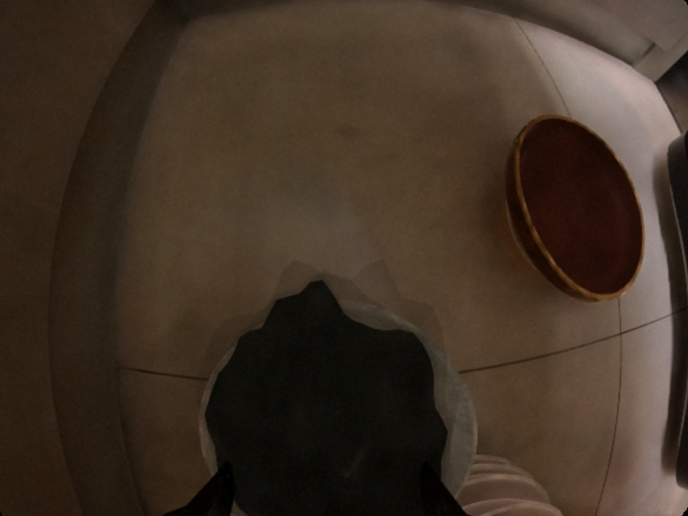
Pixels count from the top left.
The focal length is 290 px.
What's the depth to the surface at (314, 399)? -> 7.8cm.
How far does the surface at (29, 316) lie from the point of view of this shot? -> 10.8cm.
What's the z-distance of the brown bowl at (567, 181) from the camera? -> 23.7cm.
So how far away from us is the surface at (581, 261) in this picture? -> 22.2cm.
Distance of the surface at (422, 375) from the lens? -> 8.4cm.
